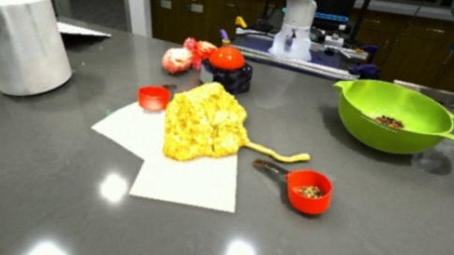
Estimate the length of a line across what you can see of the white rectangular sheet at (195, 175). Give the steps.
Actual span ≈ 16.6 cm
Edge pixels: (142, 166), (236, 182)
Span in the image = √((236 - 142)² + (182 - 166)²) = 95 px
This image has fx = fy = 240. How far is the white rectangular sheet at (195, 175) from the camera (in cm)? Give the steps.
Distance = focal length · actual span / span in the image = 240 · 16.6 / 95 = 41.9 cm
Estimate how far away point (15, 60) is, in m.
0.531
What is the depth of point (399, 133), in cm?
41.7
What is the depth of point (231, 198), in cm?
38.2
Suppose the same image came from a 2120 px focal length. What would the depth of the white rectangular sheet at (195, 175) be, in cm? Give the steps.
Distance = focal length · actual span / span in the image = 2120 · 16.6 / 95 = 370.4 cm
